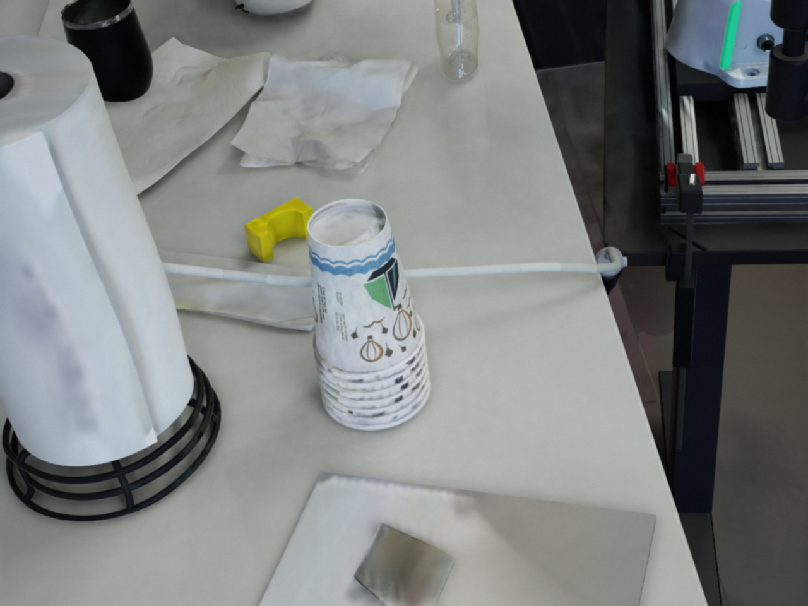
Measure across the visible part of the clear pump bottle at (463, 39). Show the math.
Physical size ≈ 4.9 cm
Edge pixels: (435, 41), (479, 39)
Size in pixels = √((479 − 435)² + (41 − 39)²) = 44 px
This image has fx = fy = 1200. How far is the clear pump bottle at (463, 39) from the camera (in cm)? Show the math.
Depth = focal length × physical size / size in pixels = 1200 × 4.9 / 44 = 133.6 cm
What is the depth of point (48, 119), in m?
0.719
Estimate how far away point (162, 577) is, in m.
0.854
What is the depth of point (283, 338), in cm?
103.7
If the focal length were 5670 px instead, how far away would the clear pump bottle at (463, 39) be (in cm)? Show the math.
Depth = focal length × physical size / size in pixels = 5670 × 4.9 / 44 = 631.4 cm
